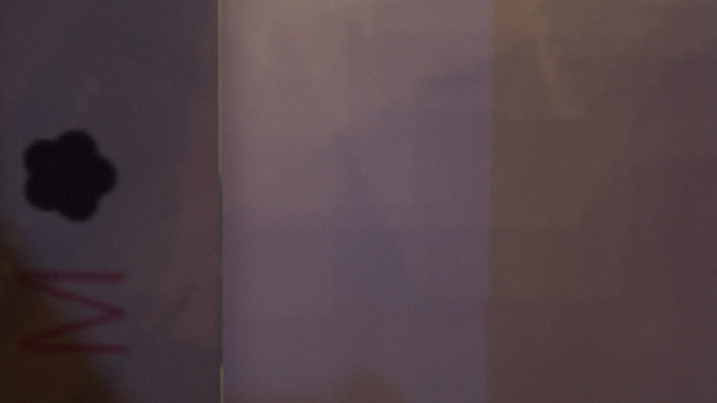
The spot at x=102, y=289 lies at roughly 0.07 metres from the camera.
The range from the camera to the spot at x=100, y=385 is 0.07 metres.
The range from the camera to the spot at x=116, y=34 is 0.06 metres.
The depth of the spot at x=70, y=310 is 0.07 metres.
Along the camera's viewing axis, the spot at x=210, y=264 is 0.07 metres out.
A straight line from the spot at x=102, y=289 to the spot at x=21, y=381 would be 0.01 metres long.
